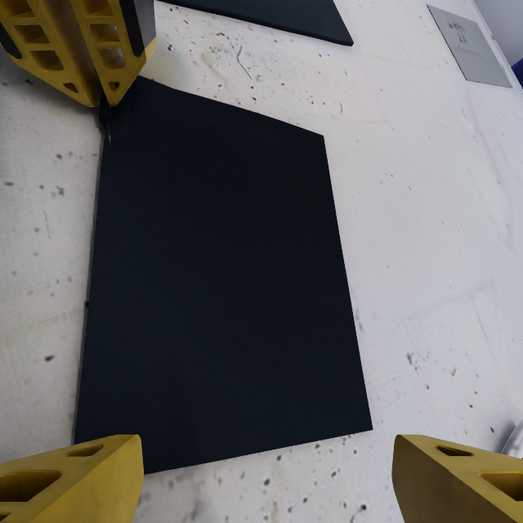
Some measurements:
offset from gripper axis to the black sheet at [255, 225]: 1 cm to the left, 4 cm up
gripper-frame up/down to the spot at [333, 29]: 22 cm up
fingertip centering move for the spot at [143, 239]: 6 cm to the left, 4 cm up
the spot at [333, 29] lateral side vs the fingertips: right
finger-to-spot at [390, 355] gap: 18 cm
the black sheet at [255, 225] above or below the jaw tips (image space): above
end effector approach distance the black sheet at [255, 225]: 15 cm
